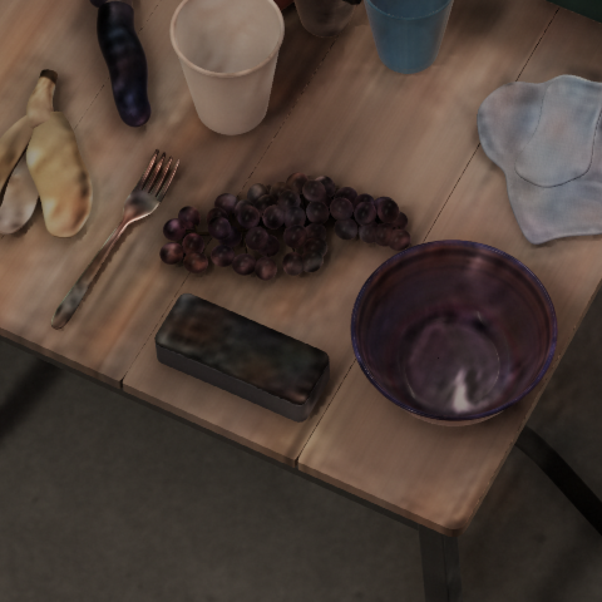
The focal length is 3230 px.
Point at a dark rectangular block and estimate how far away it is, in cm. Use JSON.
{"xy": [264, 364], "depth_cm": 249.6}
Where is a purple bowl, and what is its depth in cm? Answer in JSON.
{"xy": [487, 312], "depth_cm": 254.2}
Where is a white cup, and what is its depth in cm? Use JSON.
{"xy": [235, 88], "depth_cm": 256.4}
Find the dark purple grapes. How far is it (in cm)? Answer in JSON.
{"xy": [296, 236], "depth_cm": 255.7}
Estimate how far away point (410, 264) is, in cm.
251.9
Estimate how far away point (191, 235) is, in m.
2.58
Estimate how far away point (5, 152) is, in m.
2.62
